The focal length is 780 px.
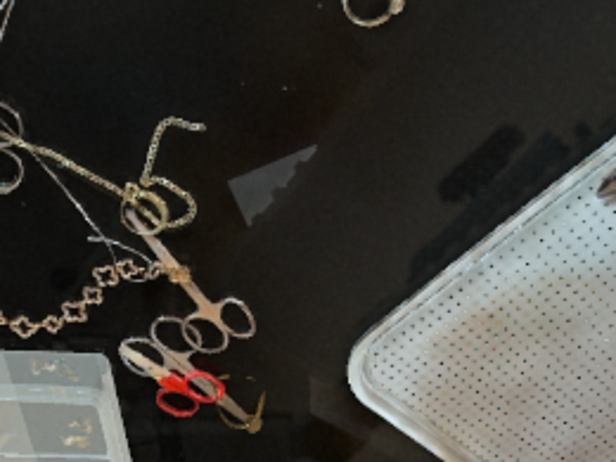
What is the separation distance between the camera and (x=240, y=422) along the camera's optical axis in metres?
0.469

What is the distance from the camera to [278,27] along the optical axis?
344 millimetres

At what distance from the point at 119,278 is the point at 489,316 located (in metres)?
0.197

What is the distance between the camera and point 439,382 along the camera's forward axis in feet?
1.444

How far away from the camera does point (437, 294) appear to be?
1.331 ft

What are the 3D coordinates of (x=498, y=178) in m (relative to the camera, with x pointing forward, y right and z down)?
(0.373, 0.091, -0.025)

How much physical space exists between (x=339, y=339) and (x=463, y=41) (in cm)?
17.4

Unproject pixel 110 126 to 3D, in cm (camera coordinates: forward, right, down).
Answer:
(37.3, -9.0, -4.7)

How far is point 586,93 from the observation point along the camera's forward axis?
0.349m

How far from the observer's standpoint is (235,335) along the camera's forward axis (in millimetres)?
430

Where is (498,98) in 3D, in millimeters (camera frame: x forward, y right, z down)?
(353, 85, -59)

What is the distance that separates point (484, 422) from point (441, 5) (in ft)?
0.805

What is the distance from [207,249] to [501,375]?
0.179 metres

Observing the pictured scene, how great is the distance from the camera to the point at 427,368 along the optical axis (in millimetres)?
435

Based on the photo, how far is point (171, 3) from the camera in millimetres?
342

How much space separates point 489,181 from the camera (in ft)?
1.227

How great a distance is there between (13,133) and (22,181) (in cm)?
2.5

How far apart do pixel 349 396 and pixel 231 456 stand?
91 millimetres
